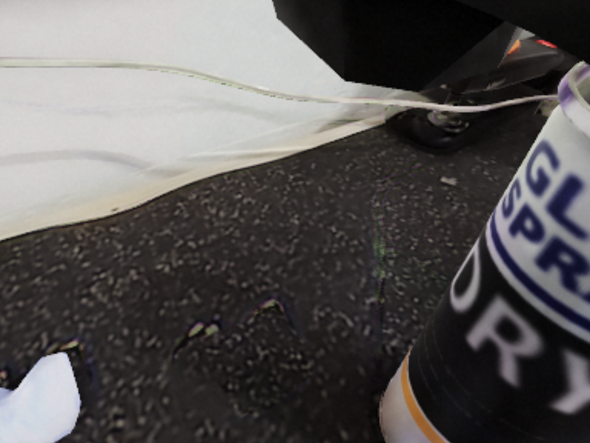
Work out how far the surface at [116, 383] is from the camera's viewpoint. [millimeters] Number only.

169

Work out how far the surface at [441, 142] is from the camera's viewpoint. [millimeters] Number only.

333

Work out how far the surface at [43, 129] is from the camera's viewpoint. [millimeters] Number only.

239

